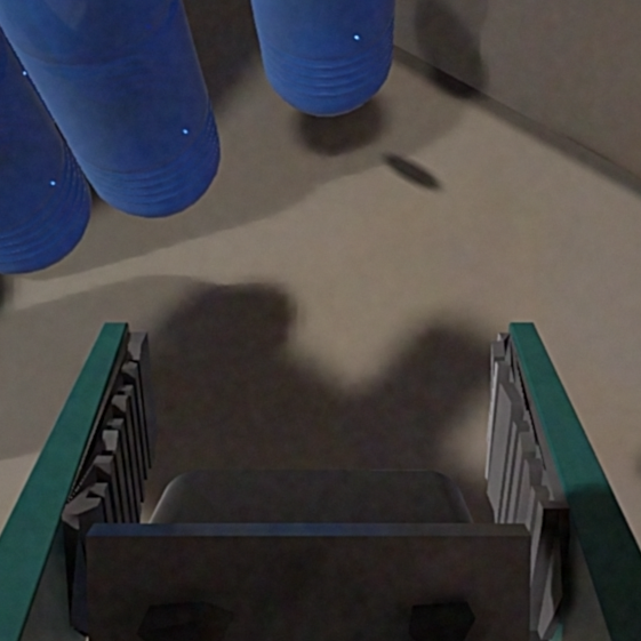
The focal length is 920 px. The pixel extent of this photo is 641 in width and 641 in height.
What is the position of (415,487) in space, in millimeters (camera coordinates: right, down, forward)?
(7, 12, 70)

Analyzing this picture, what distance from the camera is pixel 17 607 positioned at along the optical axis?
107mm

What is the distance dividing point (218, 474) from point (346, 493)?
0.035ft

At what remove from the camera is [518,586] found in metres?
0.06

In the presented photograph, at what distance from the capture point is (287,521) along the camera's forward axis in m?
0.06

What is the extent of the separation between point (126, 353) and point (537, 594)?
0.233ft

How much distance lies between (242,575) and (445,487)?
0.064 feet

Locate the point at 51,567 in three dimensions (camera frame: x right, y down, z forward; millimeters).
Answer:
(-33, 30, 115)

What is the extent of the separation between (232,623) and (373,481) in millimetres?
18

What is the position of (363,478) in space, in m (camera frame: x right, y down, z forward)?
(0.003, 0.012, 0.072)

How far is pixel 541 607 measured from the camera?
0.13 meters

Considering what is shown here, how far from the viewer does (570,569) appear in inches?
4.70

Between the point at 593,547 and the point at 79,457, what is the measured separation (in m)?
0.07

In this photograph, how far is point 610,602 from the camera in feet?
0.35

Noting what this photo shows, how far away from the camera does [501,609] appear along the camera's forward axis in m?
0.06

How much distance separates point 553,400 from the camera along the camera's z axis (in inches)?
5.42

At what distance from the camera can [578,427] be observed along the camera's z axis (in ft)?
0.43
